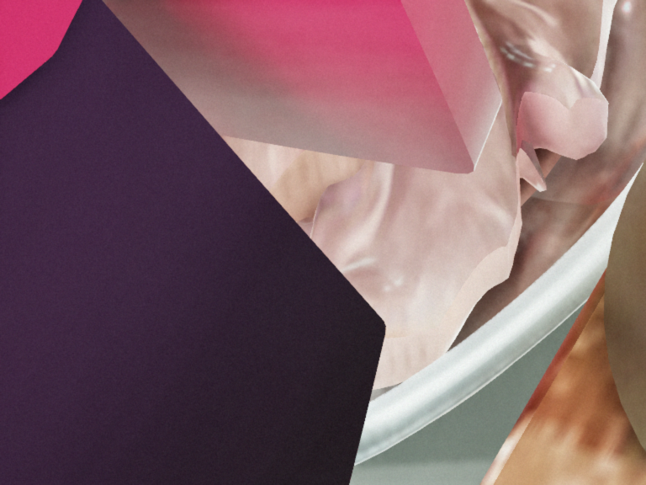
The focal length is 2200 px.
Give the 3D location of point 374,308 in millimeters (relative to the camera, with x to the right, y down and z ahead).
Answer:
(19, 24, 786)

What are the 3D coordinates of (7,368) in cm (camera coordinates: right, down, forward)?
(-7.2, 2.9, 50.2)

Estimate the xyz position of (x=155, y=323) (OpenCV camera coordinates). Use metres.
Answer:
(-0.041, 0.020, 0.539)

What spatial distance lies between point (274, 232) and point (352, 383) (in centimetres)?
6.5

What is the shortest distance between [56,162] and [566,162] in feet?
1.229

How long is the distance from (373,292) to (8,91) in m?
0.331

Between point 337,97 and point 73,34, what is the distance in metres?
0.117

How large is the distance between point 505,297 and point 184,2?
26.9 centimetres

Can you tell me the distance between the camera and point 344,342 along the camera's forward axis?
0.604 metres

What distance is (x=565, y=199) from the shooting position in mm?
826

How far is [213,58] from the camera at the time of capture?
60.0 centimetres

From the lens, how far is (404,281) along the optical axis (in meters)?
0.791

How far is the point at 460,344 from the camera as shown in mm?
681

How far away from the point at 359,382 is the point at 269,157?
224 millimetres

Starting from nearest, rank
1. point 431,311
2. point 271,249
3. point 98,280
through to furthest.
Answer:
point 98,280 → point 271,249 → point 431,311

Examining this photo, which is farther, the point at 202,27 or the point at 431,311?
the point at 431,311

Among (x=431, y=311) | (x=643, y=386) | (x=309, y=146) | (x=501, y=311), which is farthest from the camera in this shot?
(x=431, y=311)

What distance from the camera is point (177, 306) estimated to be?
0.544 meters

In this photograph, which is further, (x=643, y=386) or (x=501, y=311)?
(x=501, y=311)

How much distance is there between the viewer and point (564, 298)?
2.208ft

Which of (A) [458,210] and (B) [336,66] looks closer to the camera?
(B) [336,66]

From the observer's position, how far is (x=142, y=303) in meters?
0.534

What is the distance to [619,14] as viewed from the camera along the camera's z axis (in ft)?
2.870
